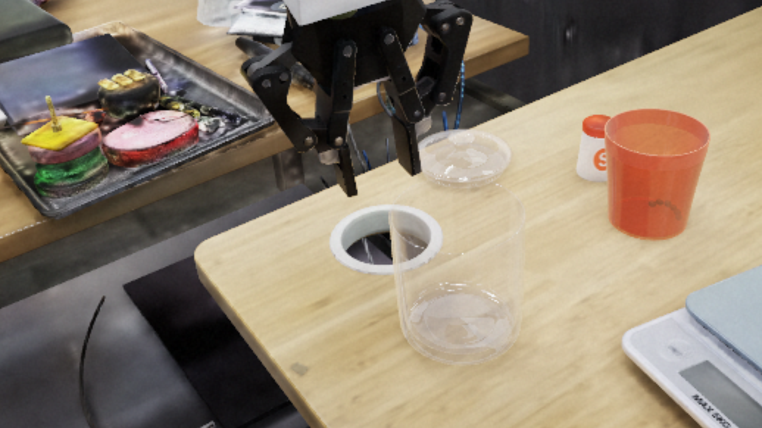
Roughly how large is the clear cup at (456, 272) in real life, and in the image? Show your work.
Actual span ≈ 12.7 cm
Endpoints: (456, 176), (456, 364)
Span in the image = 364 - 176 = 188 px
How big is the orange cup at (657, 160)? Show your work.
Actual span ≈ 10.5 cm
Endpoints: (657, 109), (657, 239)
Span in the image = 239 - 109 = 130 px
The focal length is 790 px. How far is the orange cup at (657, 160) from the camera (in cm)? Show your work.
Depth = focal length × actual span / span in the image = 790 × 10.5 / 130 = 63.8 cm
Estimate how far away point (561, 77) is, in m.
2.148
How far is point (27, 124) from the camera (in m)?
1.074
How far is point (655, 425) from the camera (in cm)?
47.5
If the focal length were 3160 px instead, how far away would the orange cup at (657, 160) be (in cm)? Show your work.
Depth = focal length × actual span / span in the image = 3160 × 10.5 / 130 = 255.2 cm
